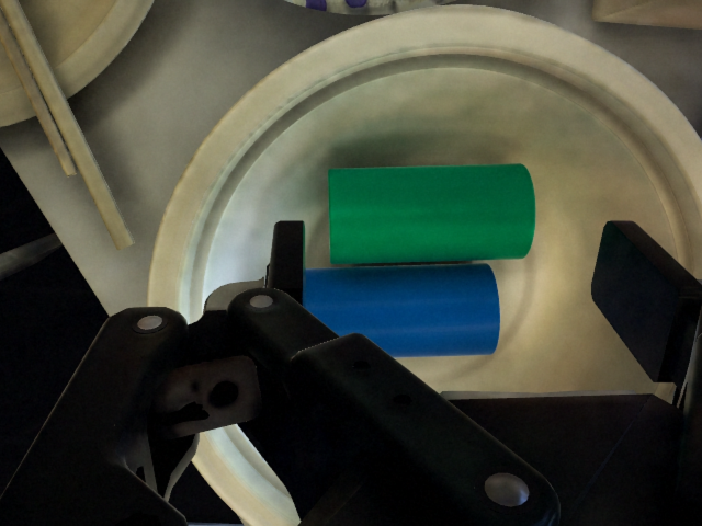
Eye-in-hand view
Let me know whether the chopsticks at (38, 110) is farther from the camera than 400 millimetres. -> no
At what distance from the camera does the green block at (386, 202) appear? Reply in plain English. -> I'd estimate 188 millimetres.
Of the surface at (671, 364) and the chopstick at (98, 192), which sits deeper in the scene? Reply in plain English. -> The chopstick at (98, 192) is the more distant one.
The surface at (361, 72) or the surface at (35, 195), farther from camera? Reply in plain English. -> The surface at (35, 195) is further.
The chopstick at (98, 192) from the chopsticks at (38, 110), distance? Reply in plain English. -> My estimate is 28 millimetres.
Seen from the camera, which is farther off, the surface at (561, 318) or the surface at (421, 176)? Reply in plain English. -> It would be the surface at (561, 318).
